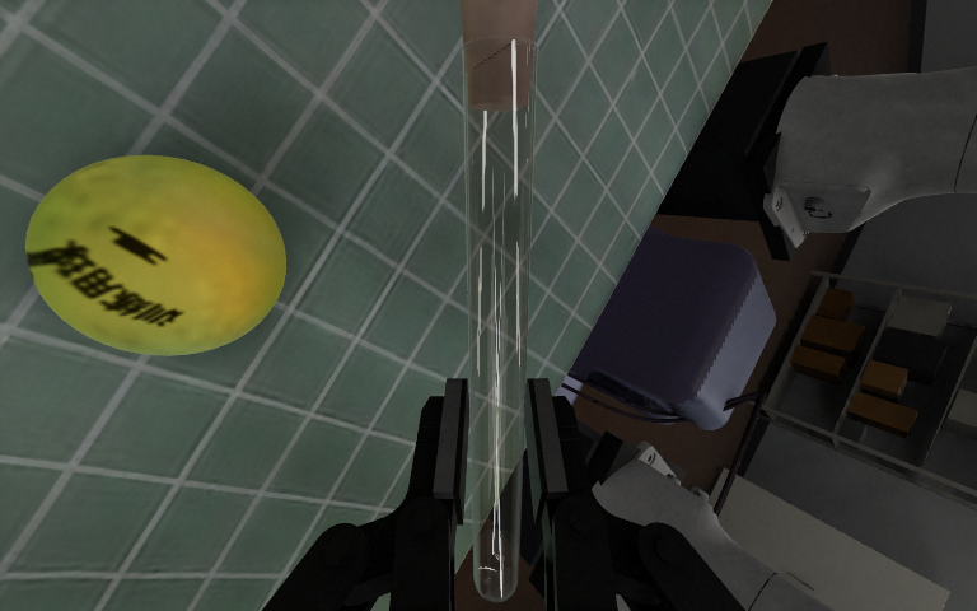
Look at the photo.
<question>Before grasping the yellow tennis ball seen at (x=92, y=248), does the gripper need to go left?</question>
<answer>yep</answer>
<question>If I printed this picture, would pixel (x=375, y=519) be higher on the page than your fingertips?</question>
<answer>Nope.</answer>
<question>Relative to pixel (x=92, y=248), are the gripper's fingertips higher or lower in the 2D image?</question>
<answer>In the 2D image, the gripper's fingertips appear lower than pixel (x=92, y=248).</answer>
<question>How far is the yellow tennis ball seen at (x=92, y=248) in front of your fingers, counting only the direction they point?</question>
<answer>About 1.4 centimetres along the axis.</answer>
